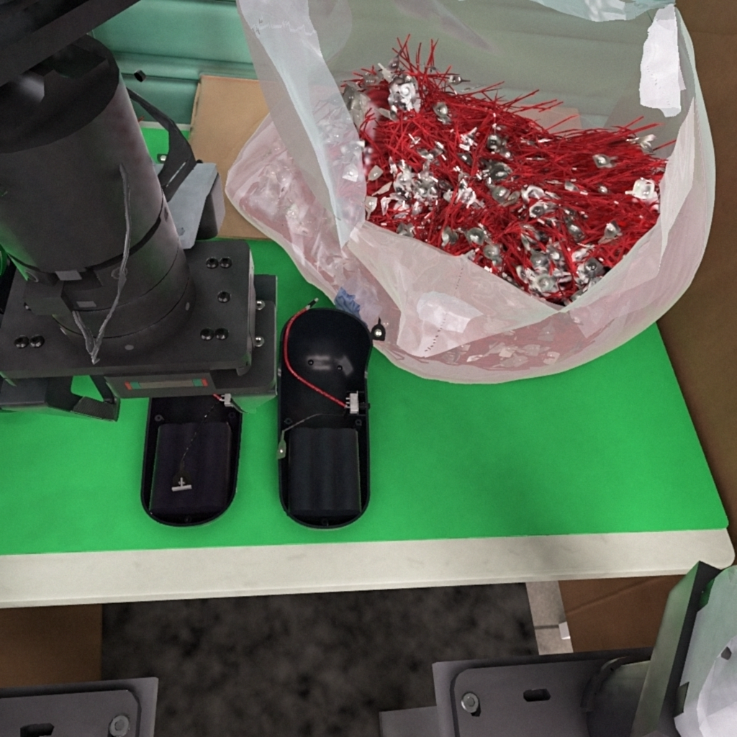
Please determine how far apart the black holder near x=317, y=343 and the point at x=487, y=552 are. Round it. 18 centimeters
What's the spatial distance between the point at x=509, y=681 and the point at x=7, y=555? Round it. Around 29 centimeters, point to point.
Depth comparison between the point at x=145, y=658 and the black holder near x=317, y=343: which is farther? The point at x=145, y=658, by depth.
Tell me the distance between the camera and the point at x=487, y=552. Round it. About 39 centimeters from the camera.
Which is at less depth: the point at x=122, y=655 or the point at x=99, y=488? I'd say the point at x=99, y=488.
